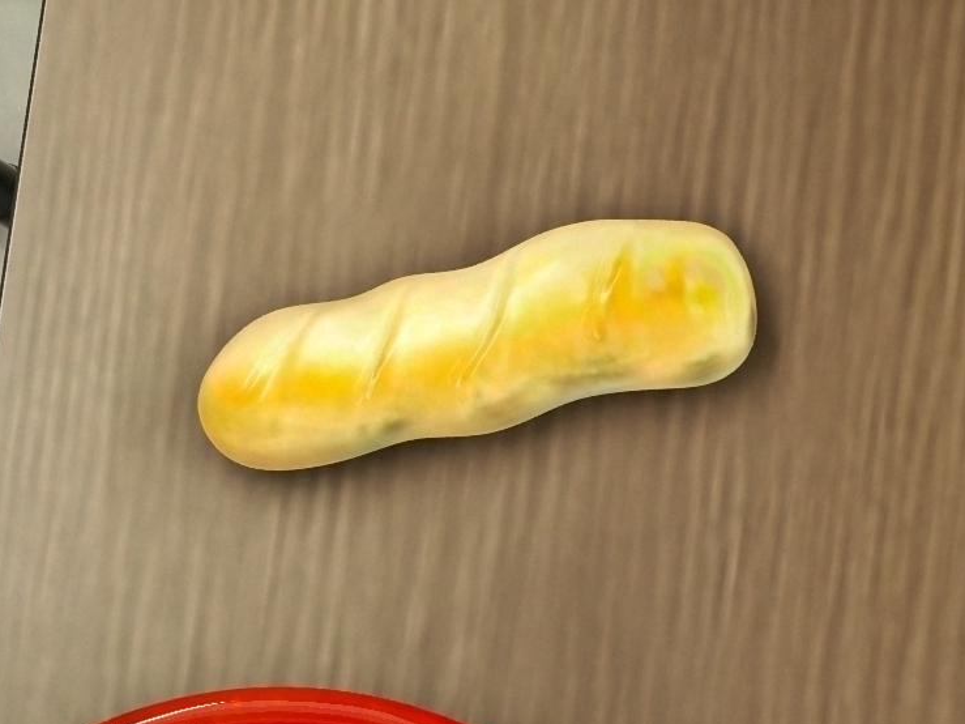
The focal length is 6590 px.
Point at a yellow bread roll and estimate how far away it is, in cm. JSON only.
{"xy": [332, 362], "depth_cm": 116.2}
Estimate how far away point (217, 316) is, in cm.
119.2
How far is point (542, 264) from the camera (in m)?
1.163
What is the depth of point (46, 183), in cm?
119.8
